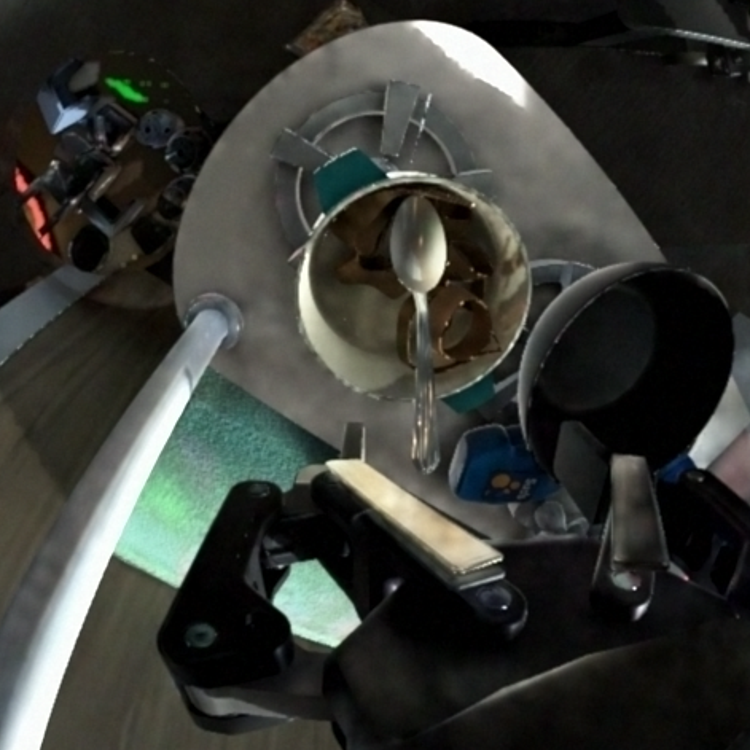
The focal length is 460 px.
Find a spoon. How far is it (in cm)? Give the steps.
Position in the image: (416, 261)
Endpoints: (417, 195), (417, 469)
Span in pixels = 469 - 195 = 274 px
Actual span: about 14.5 cm
Depth = focal length * actual span / span in pixels = 460 * 14.5 / 274 = 24.3 cm
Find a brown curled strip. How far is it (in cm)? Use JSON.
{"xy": [381, 201], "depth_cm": 23.5}
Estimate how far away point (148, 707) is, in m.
0.430
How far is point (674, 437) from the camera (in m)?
0.315
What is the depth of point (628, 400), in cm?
34.6
